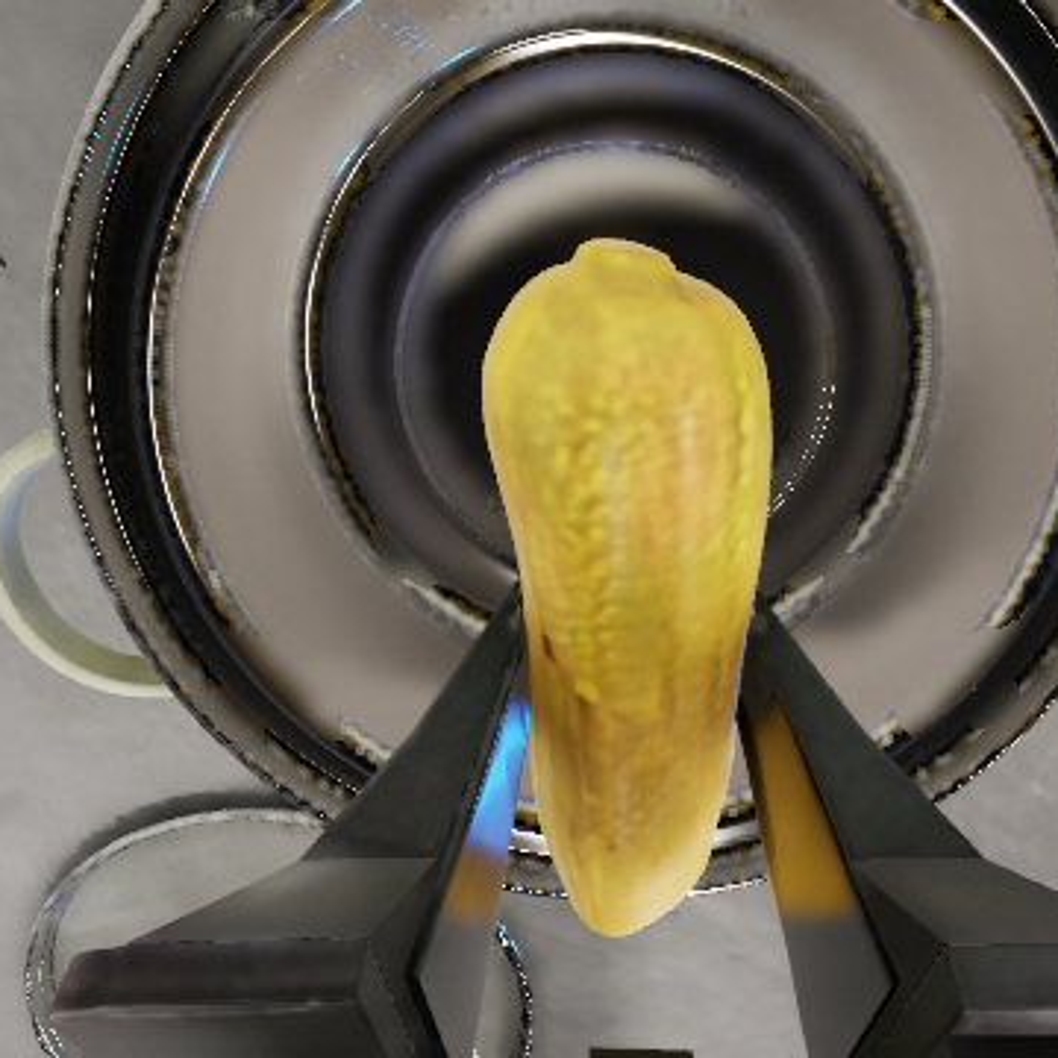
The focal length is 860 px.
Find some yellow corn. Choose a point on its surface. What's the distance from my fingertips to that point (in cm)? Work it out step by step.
Where the fingertips would meet: at (631, 598), depth: about 14.9 cm
Yellow corn: at (633, 365), depth: about 10.1 cm
Ahead = object depth - fingertip depth = 10.1 - 14.9 = -4.8 cm
Right of the fingertips: about -0.1 cm
Down from the fingertips: about -3.1 cm
Total distance = sqrt(ahead^2 + right^2 + down^2) = sqrt((-4.8)^2 + (-0.1)^2 + (-3.1)^2) = 5.7 cm
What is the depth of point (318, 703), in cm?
21.3
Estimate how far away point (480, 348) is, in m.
0.255
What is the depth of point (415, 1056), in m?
0.097
